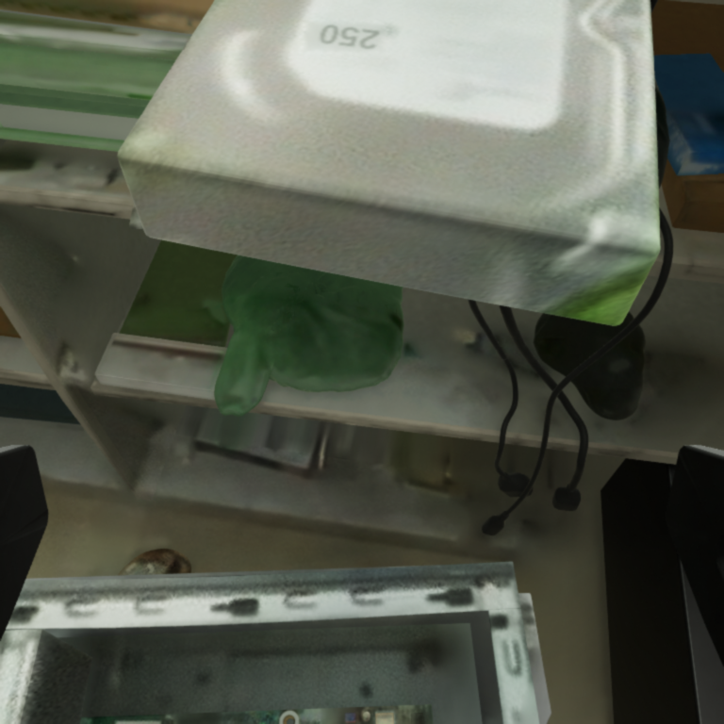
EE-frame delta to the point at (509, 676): Right by 2.5 in, down by 6.8 in and forward by 4.5 in
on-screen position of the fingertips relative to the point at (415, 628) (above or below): Above
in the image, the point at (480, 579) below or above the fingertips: Below
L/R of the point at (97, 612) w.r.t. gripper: Left
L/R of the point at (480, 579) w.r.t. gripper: Right
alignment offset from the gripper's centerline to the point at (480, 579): Right by 2.2 in and down by 6.0 in
